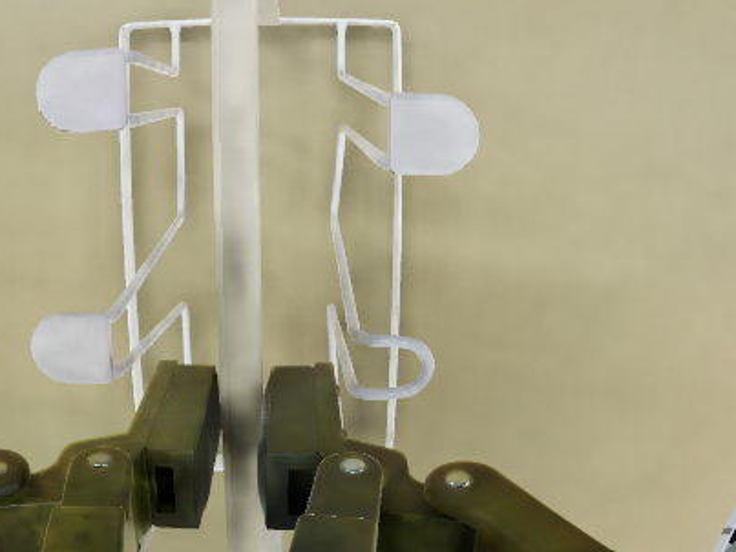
The estimated depth of the white cup rack located at (72, 357) from the camera is 17 cm.
The point at (614, 152) appears at a camera distance of 35 cm.
Relative to the camera, the point at (26, 313) sits at a depth of 33 cm.
From the camera, the point at (700, 10) is more distant than the point at (397, 512) by 22 cm.
The scene depth at the point at (417, 158) is 17 cm.
